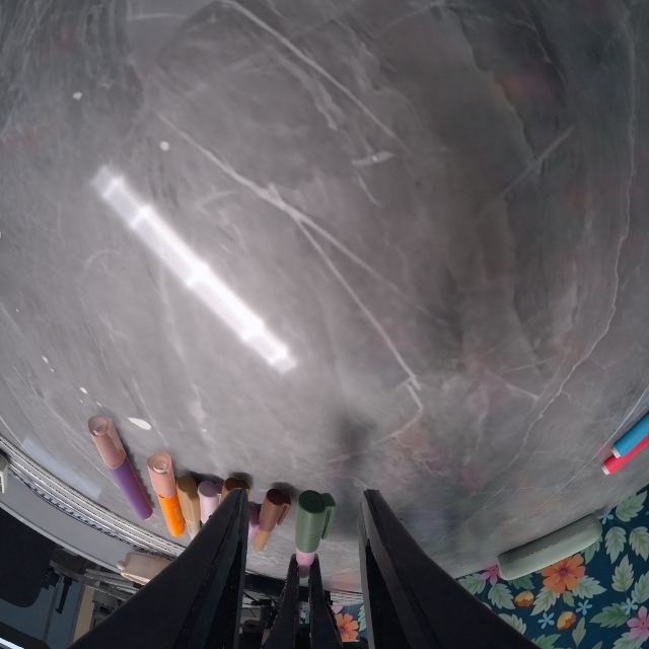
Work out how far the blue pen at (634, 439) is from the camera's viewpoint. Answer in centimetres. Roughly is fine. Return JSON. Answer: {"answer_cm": 17}
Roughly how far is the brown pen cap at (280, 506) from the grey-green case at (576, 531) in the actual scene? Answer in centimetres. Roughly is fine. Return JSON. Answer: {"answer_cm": 47}
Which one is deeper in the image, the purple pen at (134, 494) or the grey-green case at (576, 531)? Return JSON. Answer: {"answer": "grey-green case"}
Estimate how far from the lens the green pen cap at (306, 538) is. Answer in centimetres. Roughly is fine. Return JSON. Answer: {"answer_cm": 13}
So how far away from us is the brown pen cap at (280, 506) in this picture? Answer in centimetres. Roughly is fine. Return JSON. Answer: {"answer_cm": 17}
